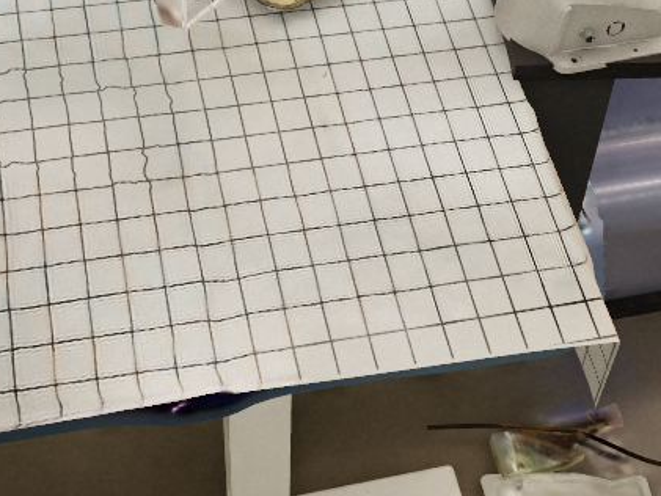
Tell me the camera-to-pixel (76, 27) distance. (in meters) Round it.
1.7 meters

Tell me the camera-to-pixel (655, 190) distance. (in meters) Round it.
2.0 meters

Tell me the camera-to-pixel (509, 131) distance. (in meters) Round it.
1.6 meters

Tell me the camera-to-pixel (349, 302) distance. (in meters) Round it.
1.5 meters

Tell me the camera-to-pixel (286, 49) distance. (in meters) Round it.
1.7 meters

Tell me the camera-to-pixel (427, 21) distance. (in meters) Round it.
1.7 meters

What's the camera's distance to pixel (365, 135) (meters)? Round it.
1.6 meters

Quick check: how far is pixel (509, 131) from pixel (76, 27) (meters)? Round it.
0.5 meters

